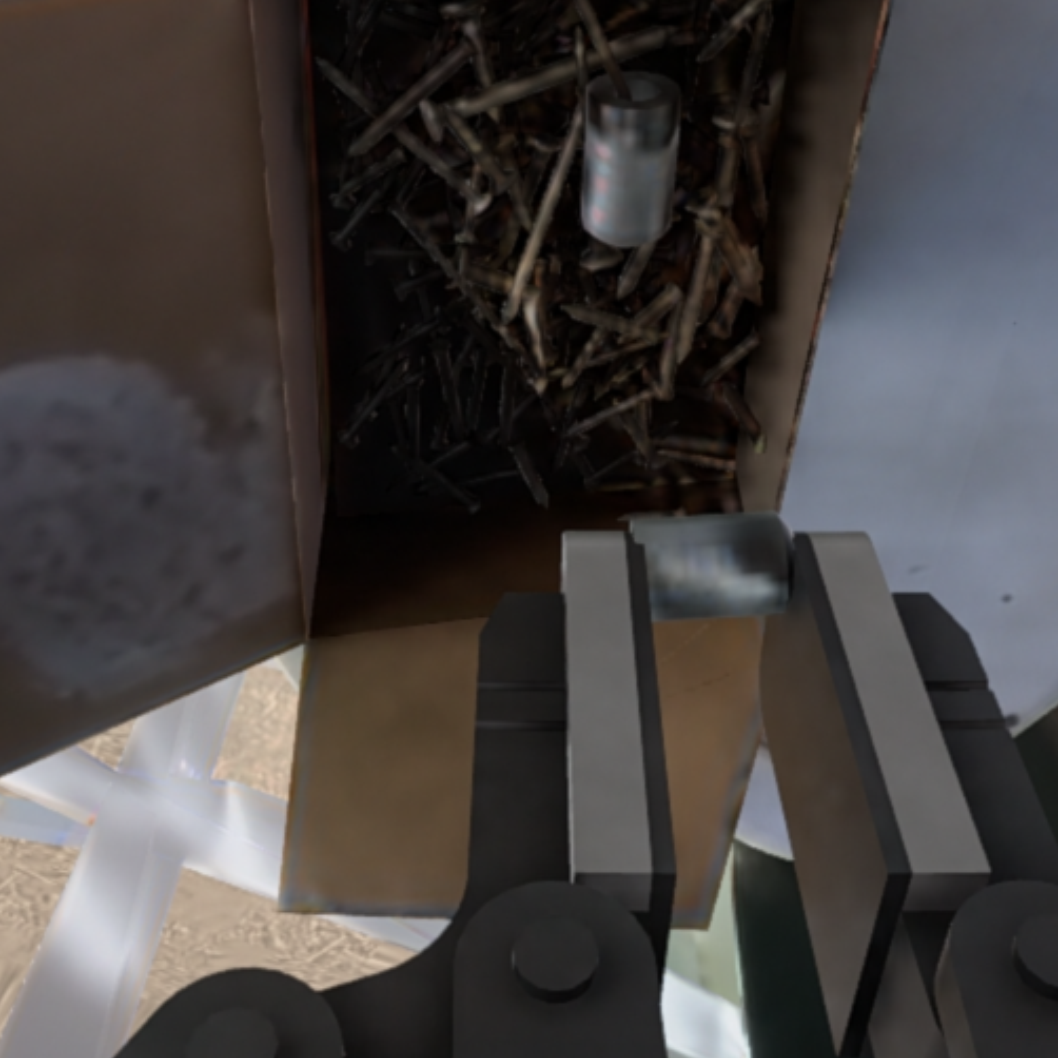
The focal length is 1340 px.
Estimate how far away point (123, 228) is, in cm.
12.6
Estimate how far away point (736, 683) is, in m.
0.17
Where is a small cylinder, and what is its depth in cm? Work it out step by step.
Position in the image: (637, 163)
Edge pixels: (627, 246), (634, 71)
Size in pixels = √((634 − 627)² + (246 − 71)²) = 175 px
Physical size ≈ 1.9 cm
Depth = focal length × physical size ÷ size in pixels = 1340 × 1.9 ÷ 175 = 14.5 cm
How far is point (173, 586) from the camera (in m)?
0.15
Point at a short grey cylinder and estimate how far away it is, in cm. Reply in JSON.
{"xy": [696, 565], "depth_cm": 11.1}
